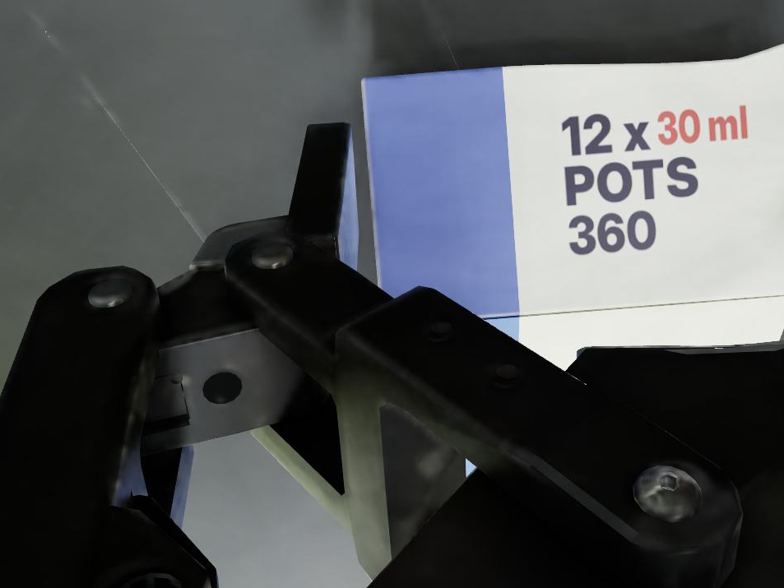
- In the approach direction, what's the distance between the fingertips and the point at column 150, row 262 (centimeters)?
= 3
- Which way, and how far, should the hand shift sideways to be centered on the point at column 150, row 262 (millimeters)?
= left: 92
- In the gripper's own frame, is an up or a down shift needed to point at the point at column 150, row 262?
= down
